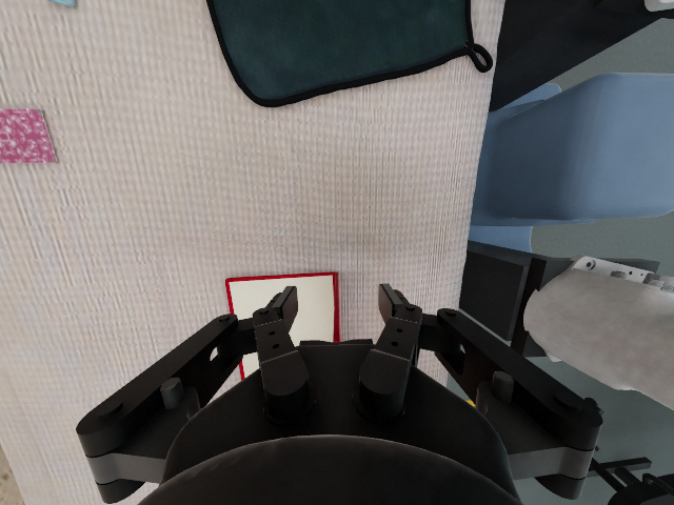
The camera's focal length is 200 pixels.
Quick check: how far is point <277, 338> from point <196, 400>?
a: 1.2 inches b: 0.4 inches c: 0.7 inches d: 0.2 inches
a

Depth estimate for point <317, 182>, please.
a: 2.7 inches b: 10.6 inches c: 5.4 inches
b

Quick sanity check: point <353, 92> more than 5.8 inches out from the camera?
a: Yes b: No
a

Please tell me the depth of point <335, 366> as seen from the camera.
a: 1.3 inches b: 5.8 inches c: 2.7 inches
c

Quick one: depth of point <144, 104>?
a: 4.3 inches b: 9.2 inches
b

